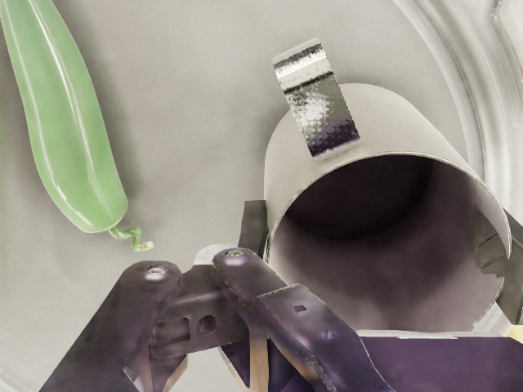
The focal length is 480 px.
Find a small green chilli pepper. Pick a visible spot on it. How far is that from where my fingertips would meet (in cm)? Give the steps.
Where the fingertips would meet: at (365, 217), depth ≈ 16.9 cm
Small green chilli pepper: at (88, 170), depth ≈ 19.7 cm
Forward = object depth − fingertip depth = 19.7 − 16.9 = 2.8 cm
Right of the fingertips ≈ -10.7 cm
Down from the fingertips ≈ -1.8 cm
Total distance = √(forward² + right² + down²) = √(2.8² + (-10.7)² + (-1.8)²) = 11.2 cm
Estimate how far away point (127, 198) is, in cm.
23.0
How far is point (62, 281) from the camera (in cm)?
25.0
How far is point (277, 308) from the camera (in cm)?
9.3
